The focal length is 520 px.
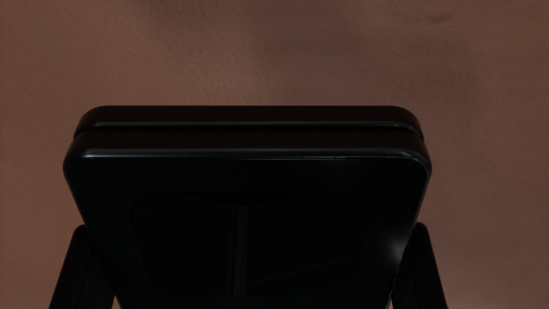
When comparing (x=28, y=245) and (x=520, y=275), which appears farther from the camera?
(x=520, y=275)

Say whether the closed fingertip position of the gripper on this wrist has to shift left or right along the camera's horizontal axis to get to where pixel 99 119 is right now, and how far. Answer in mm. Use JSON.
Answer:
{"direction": "left", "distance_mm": 29}

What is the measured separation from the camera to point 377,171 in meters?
0.099

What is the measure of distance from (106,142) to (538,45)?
160 mm

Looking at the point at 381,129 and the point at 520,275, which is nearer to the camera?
the point at 381,129

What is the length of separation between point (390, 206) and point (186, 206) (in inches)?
1.64

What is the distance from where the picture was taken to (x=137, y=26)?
0.183 metres

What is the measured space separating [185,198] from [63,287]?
0.034 metres

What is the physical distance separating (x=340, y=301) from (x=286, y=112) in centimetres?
5.7

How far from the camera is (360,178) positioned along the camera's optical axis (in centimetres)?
10.0

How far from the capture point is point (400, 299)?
0.403 ft

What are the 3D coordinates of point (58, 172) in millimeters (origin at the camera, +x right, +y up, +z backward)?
(-98, -8, -237)

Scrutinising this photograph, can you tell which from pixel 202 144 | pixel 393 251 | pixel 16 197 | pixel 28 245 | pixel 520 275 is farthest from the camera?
pixel 520 275

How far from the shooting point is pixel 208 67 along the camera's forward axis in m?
0.195

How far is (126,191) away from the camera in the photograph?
103 millimetres

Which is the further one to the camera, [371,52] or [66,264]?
[371,52]

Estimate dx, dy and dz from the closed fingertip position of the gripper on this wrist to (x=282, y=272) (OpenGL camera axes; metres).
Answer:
(0.008, -0.011, 0.013)

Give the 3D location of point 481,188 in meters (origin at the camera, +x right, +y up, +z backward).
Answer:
(0.097, -0.016, -0.244)

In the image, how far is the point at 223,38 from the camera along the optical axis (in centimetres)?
18.6

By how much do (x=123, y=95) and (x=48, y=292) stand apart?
168mm

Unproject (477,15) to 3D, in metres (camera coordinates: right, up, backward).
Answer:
(0.070, 0.048, -0.179)

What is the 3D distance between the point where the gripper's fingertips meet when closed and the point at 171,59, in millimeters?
83

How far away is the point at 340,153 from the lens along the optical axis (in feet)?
0.316

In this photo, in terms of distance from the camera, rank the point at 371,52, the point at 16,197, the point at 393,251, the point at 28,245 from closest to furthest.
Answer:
the point at 393,251 < the point at 371,52 < the point at 16,197 < the point at 28,245

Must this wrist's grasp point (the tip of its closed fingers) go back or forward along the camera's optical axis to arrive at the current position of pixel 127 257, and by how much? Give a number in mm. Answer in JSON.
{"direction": "back", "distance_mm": 18}

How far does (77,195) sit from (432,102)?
14.8 cm

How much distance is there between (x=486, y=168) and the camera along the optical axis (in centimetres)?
23.4
